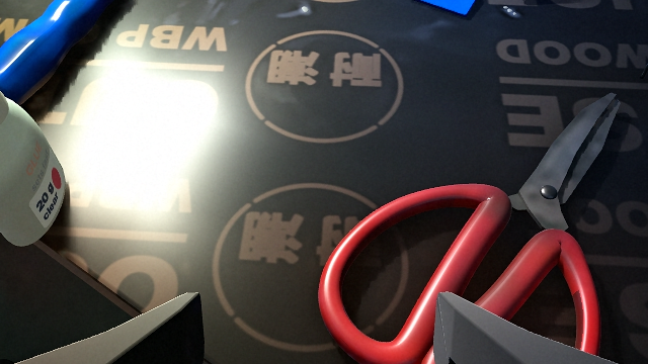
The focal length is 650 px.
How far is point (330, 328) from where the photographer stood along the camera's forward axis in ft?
0.639

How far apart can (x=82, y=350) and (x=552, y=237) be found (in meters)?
0.164

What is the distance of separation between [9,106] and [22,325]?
993mm

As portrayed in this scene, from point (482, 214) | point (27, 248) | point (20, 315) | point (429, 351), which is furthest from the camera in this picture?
point (27, 248)

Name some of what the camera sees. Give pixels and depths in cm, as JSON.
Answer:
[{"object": "red scissors", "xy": [548, 192], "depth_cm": 22.2}]

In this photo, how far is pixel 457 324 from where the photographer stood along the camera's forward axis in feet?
0.361

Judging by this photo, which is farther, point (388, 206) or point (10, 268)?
point (10, 268)

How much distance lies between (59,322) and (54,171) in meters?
0.945

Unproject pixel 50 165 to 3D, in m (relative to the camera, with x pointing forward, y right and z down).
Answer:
(0.217, -0.092, -0.006)

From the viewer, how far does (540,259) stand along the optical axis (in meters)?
0.206

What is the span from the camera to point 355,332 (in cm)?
19.2

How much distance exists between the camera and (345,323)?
194 mm

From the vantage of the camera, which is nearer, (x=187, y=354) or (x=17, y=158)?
(x=187, y=354)

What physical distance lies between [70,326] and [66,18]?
0.911m

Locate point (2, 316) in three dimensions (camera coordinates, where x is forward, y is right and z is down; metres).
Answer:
(1.075, -0.532, 0.224)

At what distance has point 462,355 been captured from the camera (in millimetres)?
107

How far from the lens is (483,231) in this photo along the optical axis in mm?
212

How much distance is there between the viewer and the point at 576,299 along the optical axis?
20.1 cm
